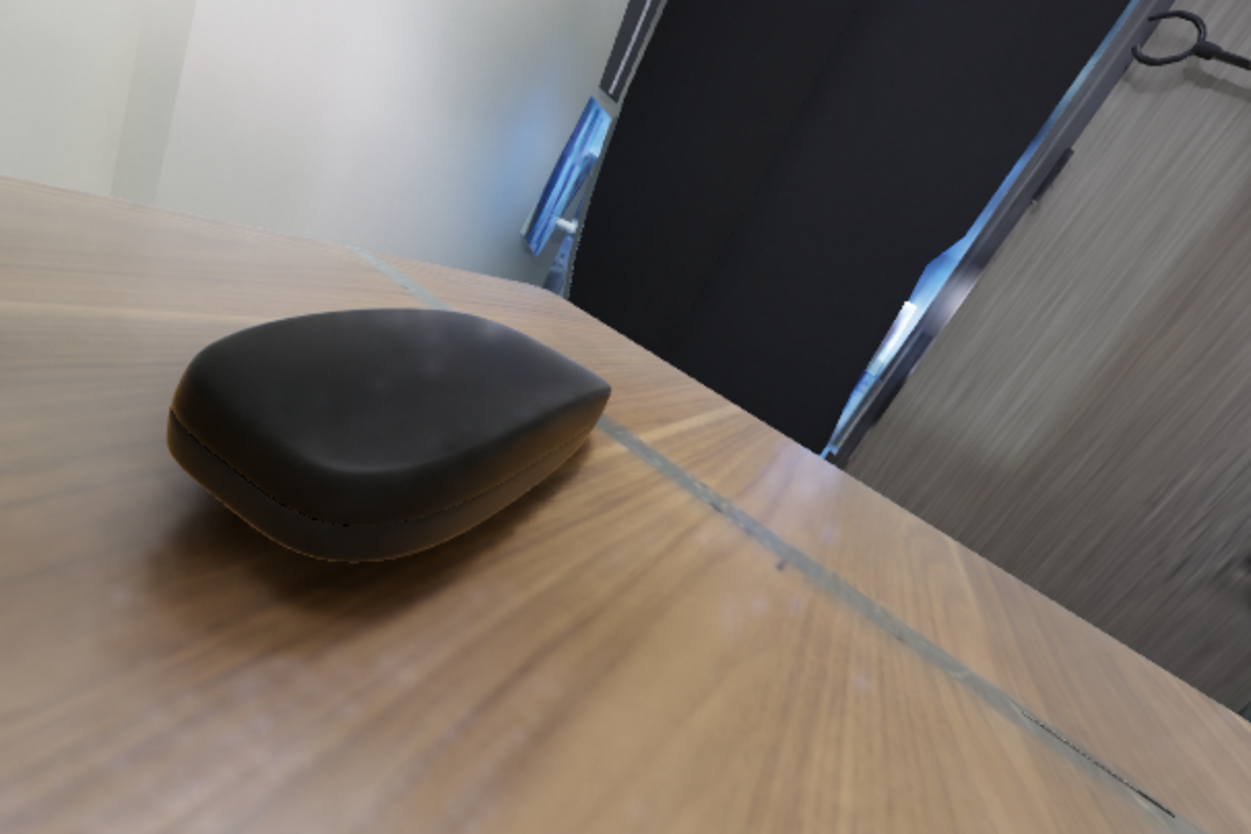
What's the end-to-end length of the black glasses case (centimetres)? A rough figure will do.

11

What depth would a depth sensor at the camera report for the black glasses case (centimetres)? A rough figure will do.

11

